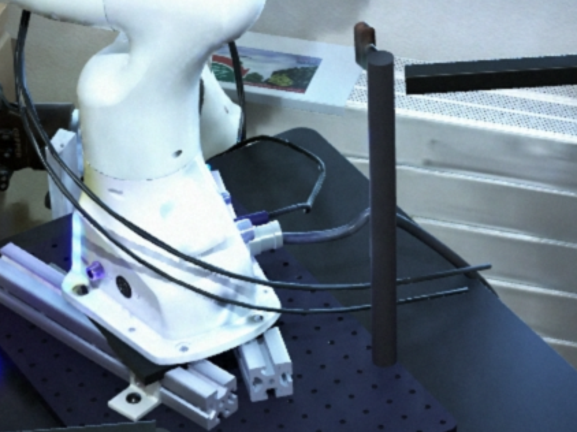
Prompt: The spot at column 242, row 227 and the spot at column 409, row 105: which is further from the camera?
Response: the spot at column 409, row 105

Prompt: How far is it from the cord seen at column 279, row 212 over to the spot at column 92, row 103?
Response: 26 cm

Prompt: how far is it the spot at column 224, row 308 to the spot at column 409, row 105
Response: 69 cm

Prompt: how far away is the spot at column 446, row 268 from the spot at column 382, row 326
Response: 19 cm

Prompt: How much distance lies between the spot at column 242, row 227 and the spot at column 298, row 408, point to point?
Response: 18 cm

